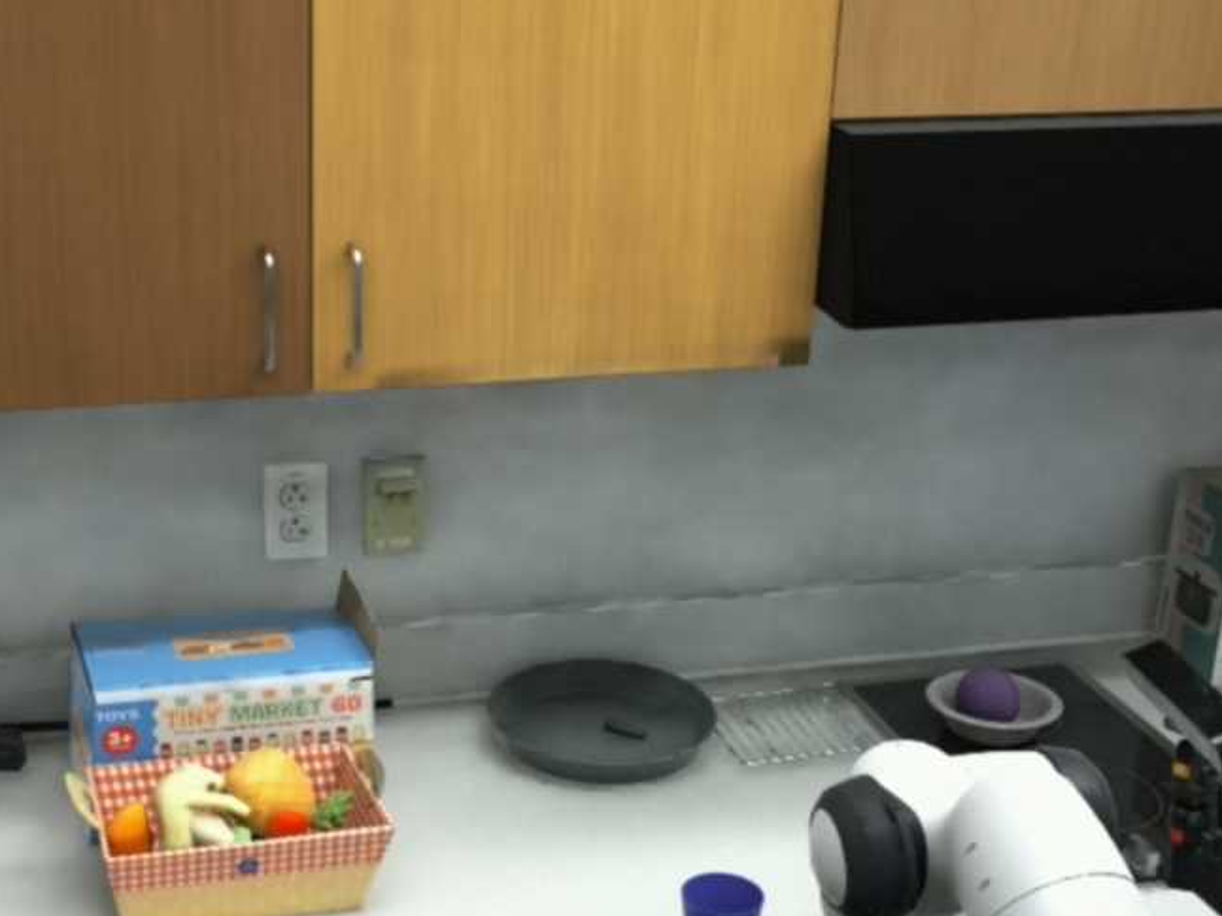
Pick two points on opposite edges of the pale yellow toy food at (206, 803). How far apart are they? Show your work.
Physical span ≈ 7.7 cm
Edges: (154, 810), (237, 800)
Span in the image = sqrt((237 - 154)^2 + (810 - 800)^2) = 84 px
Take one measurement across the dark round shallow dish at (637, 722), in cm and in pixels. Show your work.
Physical span ≈ 24.9 cm
Edges: (491, 722), (717, 722)
Span in the image = 717 - 491 = 226 px
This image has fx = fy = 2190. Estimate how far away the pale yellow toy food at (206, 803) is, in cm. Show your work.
Depth = focal length * physical span / span in the image = 2190 * 7.7 / 84 = 200.8 cm
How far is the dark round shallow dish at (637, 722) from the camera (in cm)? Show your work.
Depth = focal length * physical span / span in the image = 2190 * 24.9 / 226 = 241.3 cm
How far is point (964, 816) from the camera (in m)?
1.452
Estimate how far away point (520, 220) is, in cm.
196.2
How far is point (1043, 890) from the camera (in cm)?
138.5
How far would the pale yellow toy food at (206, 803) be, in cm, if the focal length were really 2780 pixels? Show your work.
Depth = focal length * physical span / span in the image = 2780 * 7.7 / 84 = 254.8 cm
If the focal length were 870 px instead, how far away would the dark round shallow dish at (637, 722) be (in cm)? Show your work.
Depth = focal length * physical span / span in the image = 870 * 24.9 / 226 = 95.9 cm
